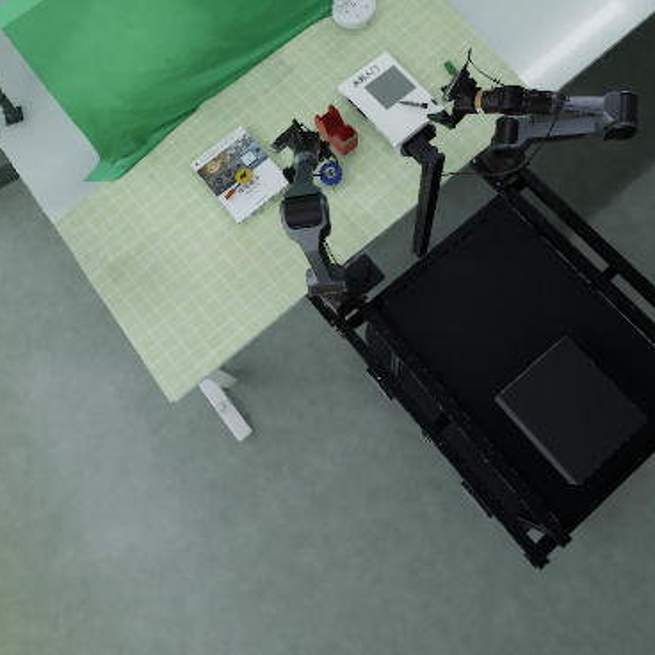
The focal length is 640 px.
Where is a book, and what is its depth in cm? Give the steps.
Pixel: (235, 146)
Edge pixels: (215, 194), (264, 153)
Size in the image = √((264 − 215)² + (194 − 153)²) = 64 px
Real size ≈ 18.2 cm
Depth = focal length × real size ÷ size in the image = 640 × 18.2 ÷ 64 = 182.0 cm
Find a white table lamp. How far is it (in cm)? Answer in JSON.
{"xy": [346, 6], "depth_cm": 194.8}
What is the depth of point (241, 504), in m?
2.225
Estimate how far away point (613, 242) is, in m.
2.430
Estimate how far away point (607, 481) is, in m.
1.519
